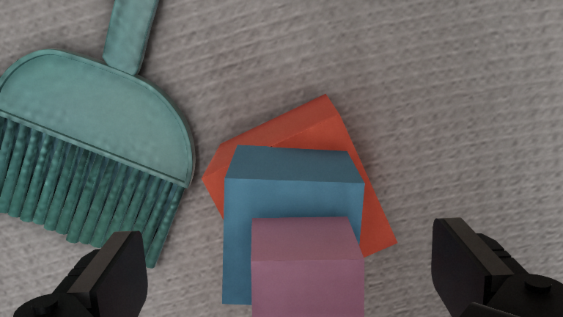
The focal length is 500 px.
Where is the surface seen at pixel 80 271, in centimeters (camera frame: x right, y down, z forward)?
(-5.2, 2.9, 12.9)

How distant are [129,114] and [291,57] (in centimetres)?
9.8

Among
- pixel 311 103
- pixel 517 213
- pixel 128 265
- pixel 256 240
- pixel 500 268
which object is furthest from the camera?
pixel 517 213

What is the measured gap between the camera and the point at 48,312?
101 millimetres

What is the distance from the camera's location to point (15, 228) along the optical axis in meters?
0.311

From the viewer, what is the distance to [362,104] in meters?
0.291

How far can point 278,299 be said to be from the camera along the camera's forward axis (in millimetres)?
153

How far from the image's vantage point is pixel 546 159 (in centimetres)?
29.9

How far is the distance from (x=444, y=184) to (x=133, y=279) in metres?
0.217

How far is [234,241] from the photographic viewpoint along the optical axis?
184mm

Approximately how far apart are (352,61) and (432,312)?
16.9cm

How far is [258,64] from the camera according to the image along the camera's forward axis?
0.286m

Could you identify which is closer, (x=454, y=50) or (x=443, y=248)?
(x=443, y=248)

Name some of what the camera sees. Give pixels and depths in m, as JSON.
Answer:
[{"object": "blue cube", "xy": [262, 194], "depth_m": 0.180}]

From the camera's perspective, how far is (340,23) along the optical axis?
11.01 inches

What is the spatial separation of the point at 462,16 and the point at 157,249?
22.3cm

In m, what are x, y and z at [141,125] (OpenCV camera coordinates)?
(-0.080, -0.019, 0.286)

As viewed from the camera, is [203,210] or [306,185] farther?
[203,210]
